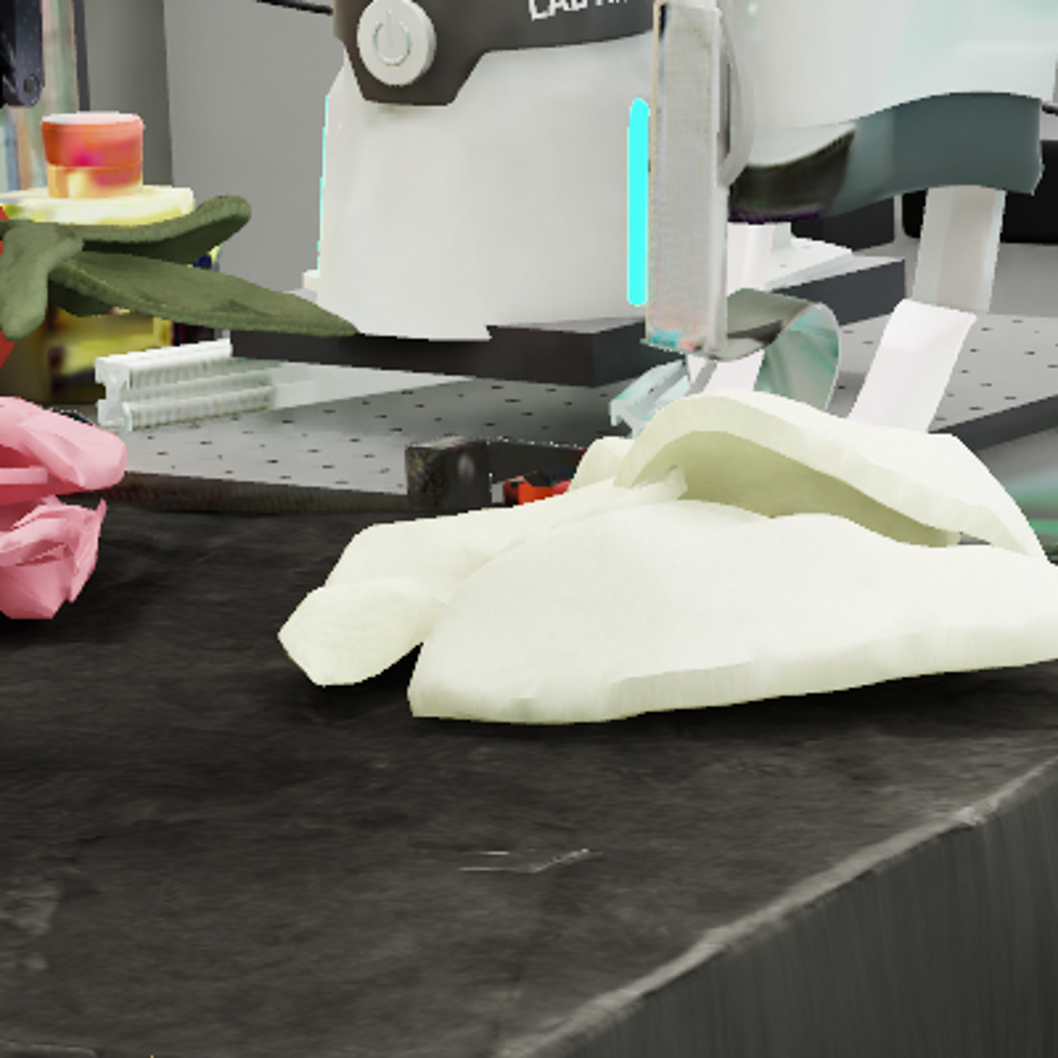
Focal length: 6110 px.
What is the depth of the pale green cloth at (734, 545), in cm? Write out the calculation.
Physical size: about 20.9 cm
Edge pixels: (302, 604), (1018, 507)
Apparent size = sqrt((1018 - 302)^2 + (604 - 507)^2) = 723 px
Distance from the camera = focal length * physical size / apparent size = 6110 * 20.9 / 723 = 176.6 cm
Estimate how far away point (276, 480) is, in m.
2.190
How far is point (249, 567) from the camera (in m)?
1.968
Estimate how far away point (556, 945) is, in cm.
146.4
